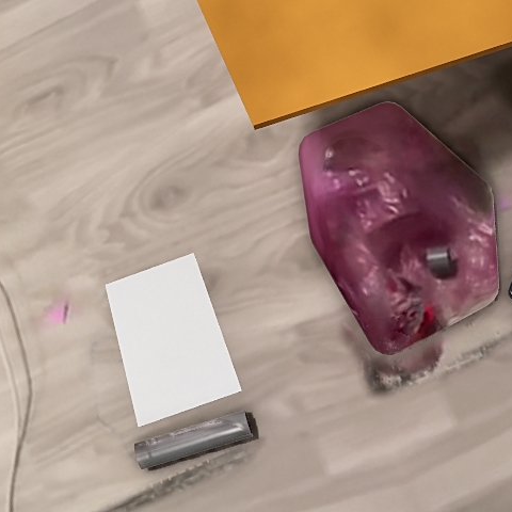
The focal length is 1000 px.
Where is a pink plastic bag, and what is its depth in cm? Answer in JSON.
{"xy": [402, 220], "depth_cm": 91.1}
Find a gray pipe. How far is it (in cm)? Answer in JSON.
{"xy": [181, 448], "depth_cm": 90.3}
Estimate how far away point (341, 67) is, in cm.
71.7
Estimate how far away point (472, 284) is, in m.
0.894
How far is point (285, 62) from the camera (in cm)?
72.5
